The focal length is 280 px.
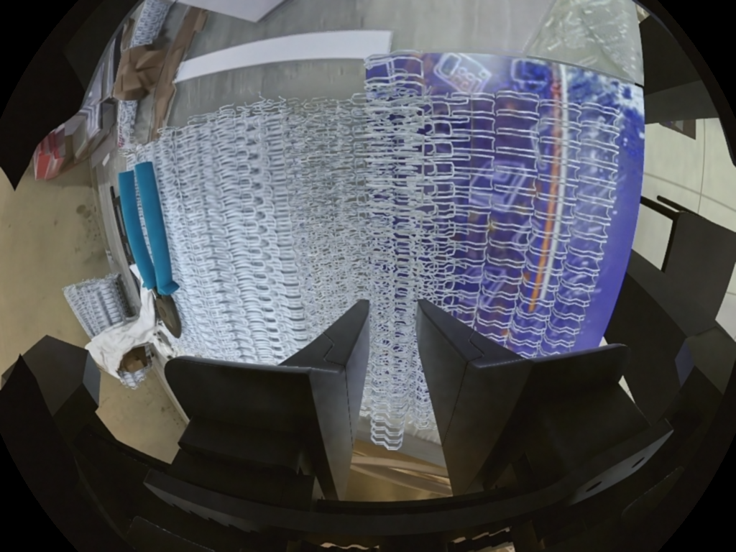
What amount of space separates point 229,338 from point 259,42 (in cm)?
21.0

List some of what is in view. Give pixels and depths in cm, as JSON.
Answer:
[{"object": "clear plastic wrap", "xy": [554, 40], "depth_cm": 7.1}, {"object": "crumpled brown strip", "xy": [164, 106], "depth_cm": 15.8}, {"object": "white wire coil", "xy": [377, 108], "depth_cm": 7.4}]

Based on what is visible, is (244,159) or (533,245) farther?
(244,159)

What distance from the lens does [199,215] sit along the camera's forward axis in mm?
152

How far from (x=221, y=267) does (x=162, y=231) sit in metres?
0.06

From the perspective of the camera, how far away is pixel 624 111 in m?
0.07

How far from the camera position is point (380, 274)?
9.8cm

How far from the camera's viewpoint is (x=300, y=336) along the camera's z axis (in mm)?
180

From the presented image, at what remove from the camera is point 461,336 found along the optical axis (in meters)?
0.07

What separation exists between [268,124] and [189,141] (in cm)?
5.7

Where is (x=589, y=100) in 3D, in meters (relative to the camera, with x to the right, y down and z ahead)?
(0.098, -0.078, 0.077)

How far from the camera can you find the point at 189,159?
0.445 feet

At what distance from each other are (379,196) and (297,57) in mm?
95

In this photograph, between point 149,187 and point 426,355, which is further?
point 149,187

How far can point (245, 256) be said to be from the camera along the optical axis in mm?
164

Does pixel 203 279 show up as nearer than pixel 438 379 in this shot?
No

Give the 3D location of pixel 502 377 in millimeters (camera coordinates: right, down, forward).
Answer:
(24, 19, 44)

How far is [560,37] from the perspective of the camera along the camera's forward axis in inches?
2.71
